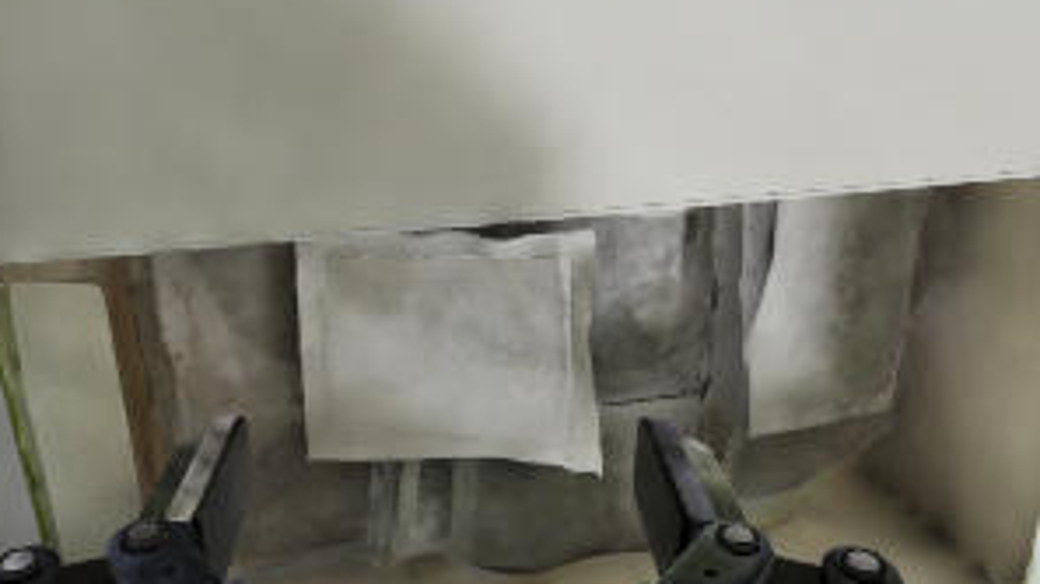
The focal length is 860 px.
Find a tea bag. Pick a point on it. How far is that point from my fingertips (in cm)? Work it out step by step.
Where the fingertips would meet: pixel (444, 419), depth ~ 20.2 cm
Tea bag: pixel (414, 354), depth ~ 21.9 cm
Ahead = object depth - fingertip depth = 21.9 - 20.2 = 1.7 cm
Right of the fingertips ~ -0.8 cm
Down from the fingertips ~ -1.4 cm
Distance = sqrt(ahead**2 + right**2 + down**2) = sqrt(1.7**2 + (-0.8)**2 + (-1.4)**2) = 2.3 cm
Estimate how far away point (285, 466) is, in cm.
24.5
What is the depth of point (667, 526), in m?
0.163
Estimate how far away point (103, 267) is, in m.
0.245
